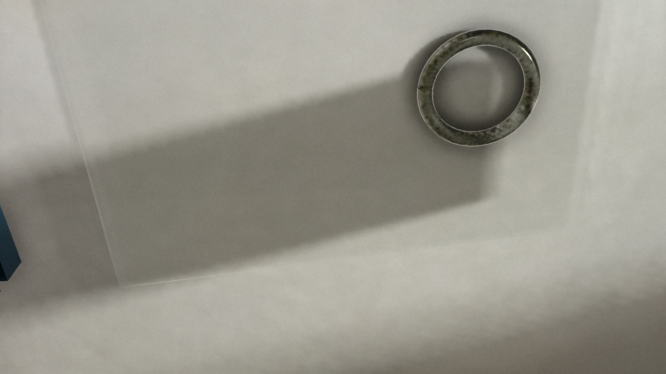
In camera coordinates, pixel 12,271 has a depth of seventy-six millimetres.
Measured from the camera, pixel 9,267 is seventy-six millimetres away.
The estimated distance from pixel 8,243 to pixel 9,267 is three millimetres.
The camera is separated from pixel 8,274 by seventy-six millimetres.
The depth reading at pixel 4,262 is seventy-five millimetres.
